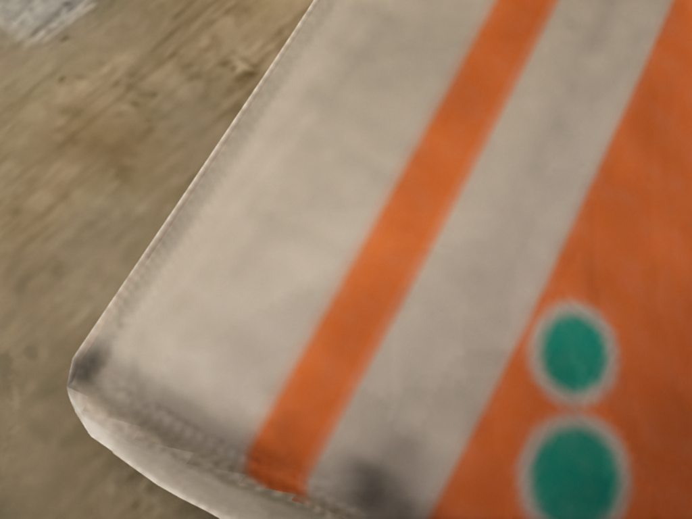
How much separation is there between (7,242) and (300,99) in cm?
14.5

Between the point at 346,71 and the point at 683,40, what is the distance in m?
0.043

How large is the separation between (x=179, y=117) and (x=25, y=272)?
0.194 ft

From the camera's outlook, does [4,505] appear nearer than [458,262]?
No

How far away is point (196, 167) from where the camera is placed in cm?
21.2

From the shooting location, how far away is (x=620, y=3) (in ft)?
0.304

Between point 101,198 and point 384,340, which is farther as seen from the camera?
point 101,198

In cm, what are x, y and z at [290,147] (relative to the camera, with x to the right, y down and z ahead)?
(-0.6, -1.1, 7.9)

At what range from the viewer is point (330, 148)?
80 mm

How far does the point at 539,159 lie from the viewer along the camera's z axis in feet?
0.278

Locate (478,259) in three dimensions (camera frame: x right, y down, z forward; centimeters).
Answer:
(1.4, 0.0, 8.0)

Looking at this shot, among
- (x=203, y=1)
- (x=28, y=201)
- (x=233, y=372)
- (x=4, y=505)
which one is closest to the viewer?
(x=233, y=372)

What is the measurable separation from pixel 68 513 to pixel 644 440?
0.137m

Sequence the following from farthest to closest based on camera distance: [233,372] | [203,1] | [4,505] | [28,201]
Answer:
[203,1] > [28,201] > [4,505] > [233,372]

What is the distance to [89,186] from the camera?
0.207 metres

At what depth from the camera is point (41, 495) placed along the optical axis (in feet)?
0.576

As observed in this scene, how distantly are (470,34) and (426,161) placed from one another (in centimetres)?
1.7

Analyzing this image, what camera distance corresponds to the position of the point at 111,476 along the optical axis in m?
0.178

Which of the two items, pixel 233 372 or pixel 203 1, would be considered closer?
pixel 233 372

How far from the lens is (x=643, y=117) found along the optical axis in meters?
0.089

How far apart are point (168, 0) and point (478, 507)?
0.654 ft

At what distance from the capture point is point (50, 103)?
0.711 ft

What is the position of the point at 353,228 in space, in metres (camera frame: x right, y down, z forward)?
(0.001, -0.003, 0.078)
